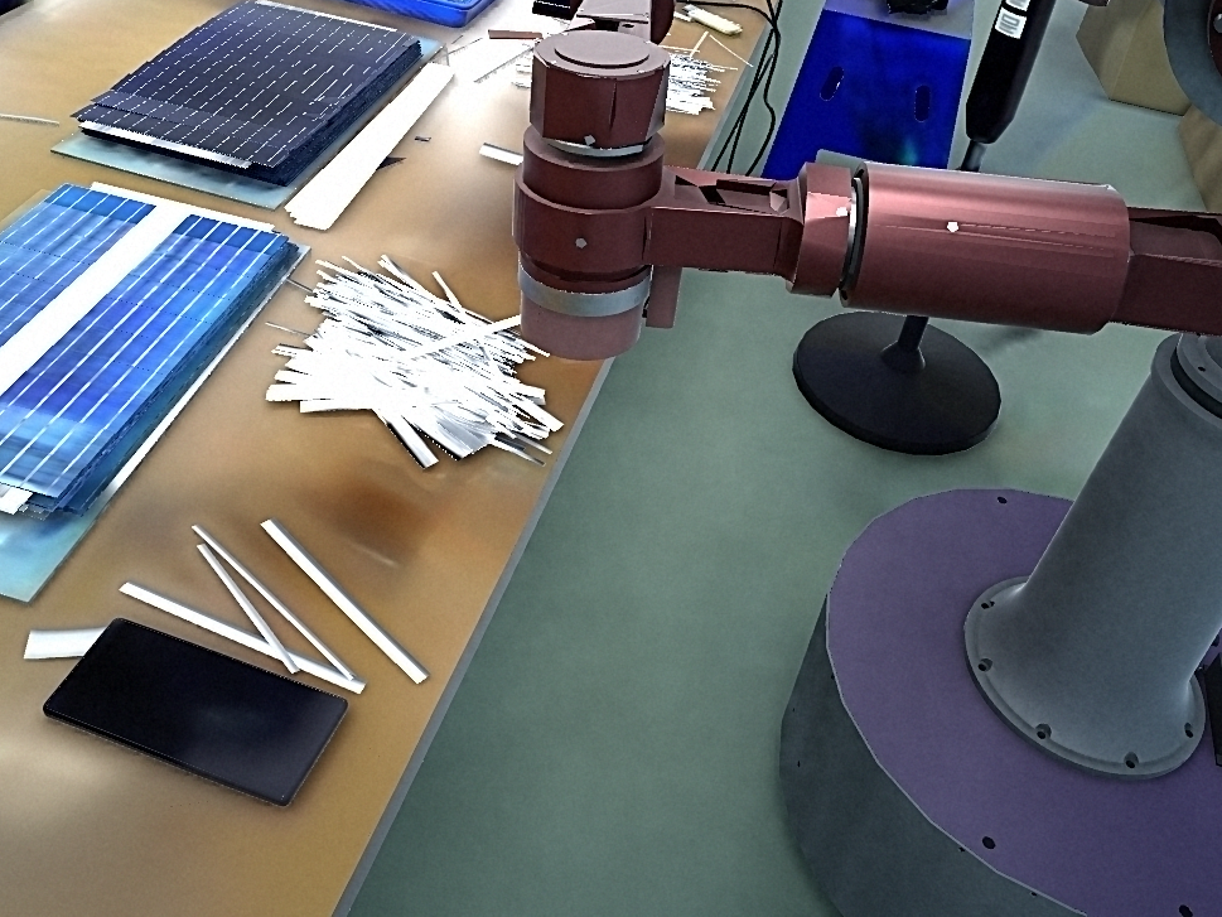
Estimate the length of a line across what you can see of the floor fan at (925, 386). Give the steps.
Physical size ≈ 37.2 cm
Edge pixels: (793, 372), (1000, 394)
Apparent size = sqrt((1000 - 793)^2 + (394 - 372)^2) = 208 px
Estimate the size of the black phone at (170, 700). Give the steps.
Physical size ≈ 15.0 cm
Edge pixels: (75, 665), (320, 755)
Apparent size = sqrt((320 - 75)^2 + (755 - 665)^2) = 261 px
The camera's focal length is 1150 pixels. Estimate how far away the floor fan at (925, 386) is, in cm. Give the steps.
Distance from the camera = focal length * physical size / apparent size = 1150 * 37.2 / 208 = 205.7 cm
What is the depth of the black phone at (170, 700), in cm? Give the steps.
Distance from the camera = focal length * physical size / apparent size = 1150 * 15.0 / 261 = 66.1 cm
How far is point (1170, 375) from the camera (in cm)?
101.5
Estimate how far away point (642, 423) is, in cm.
195.9
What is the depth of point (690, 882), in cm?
134.0
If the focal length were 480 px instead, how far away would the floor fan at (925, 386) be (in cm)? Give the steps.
Distance from the camera = focal length * physical size / apparent size = 480 * 37.2 / 208 = 85.8 cm
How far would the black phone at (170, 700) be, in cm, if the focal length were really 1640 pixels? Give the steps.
Distance from the camera = focal length * physical size / apparent size = 1640 * 15.0 / 261 = 94.3 cm
